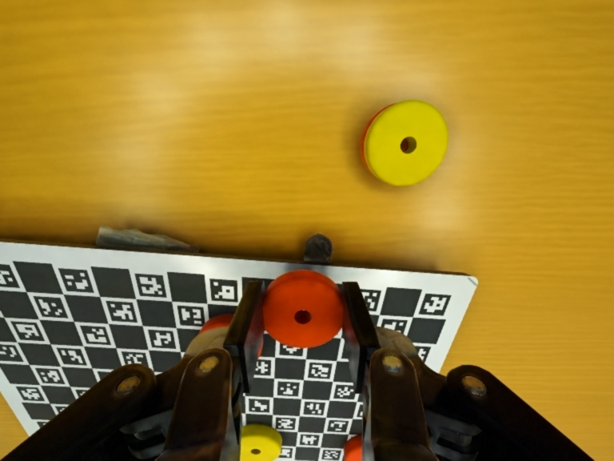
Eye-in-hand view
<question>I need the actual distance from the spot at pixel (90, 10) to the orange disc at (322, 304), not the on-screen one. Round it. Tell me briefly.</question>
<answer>approx 17 cm</answer>
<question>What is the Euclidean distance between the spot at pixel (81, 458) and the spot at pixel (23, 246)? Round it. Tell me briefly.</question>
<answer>The distance is about 13 cm.</answer>
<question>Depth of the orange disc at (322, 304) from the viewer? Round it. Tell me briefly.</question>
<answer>10 cm, roughly.</answer>
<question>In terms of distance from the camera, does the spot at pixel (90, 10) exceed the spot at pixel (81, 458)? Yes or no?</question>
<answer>yes</answer>
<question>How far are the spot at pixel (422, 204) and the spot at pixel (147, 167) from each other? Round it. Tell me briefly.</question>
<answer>Just about 16 cm.</answer>
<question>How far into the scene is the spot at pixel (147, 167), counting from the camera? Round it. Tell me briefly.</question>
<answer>It's 13 cm away.</answer>
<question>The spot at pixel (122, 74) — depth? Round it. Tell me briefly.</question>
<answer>About 12 cm from the camera.</answer>
